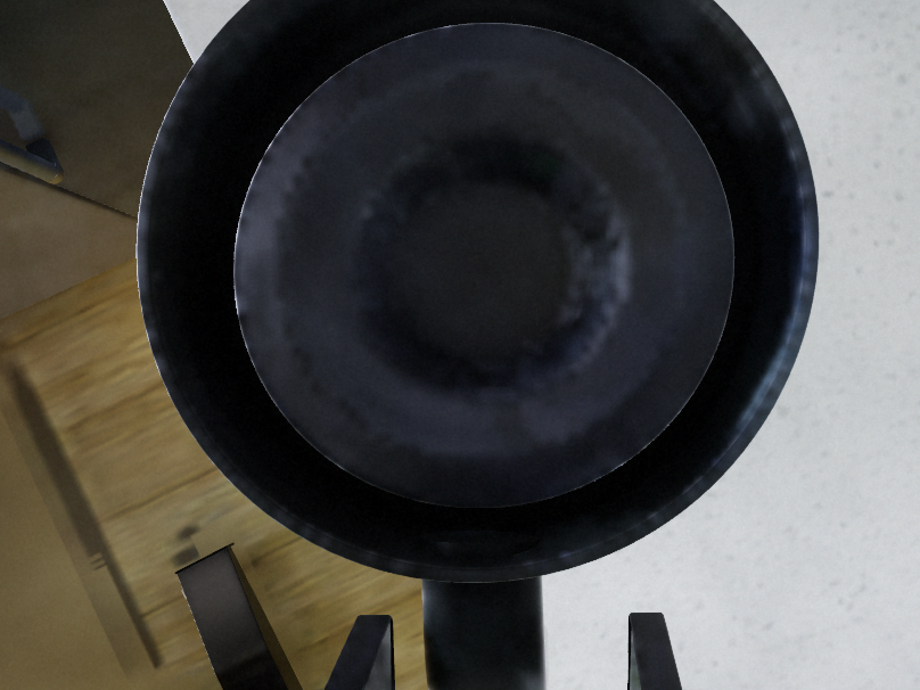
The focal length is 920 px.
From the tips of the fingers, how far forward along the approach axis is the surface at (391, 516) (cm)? 0.8 centimetres along the approach axis.
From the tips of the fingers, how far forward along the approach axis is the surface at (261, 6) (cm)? 0.7 centimetres along the approach axis.
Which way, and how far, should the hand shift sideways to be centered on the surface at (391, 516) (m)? Maybe 0.027 metres to the left.
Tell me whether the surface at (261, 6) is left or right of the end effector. My answer: left.
